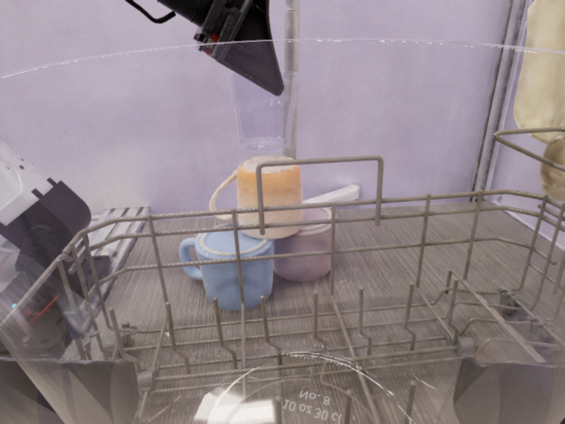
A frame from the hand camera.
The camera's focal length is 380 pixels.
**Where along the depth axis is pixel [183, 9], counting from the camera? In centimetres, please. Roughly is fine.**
39

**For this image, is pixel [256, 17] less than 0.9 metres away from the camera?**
yes

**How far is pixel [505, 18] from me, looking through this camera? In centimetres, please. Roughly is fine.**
71

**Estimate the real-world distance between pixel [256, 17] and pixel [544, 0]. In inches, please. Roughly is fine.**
12

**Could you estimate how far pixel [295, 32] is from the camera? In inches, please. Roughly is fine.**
22

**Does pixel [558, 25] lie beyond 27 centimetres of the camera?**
yes

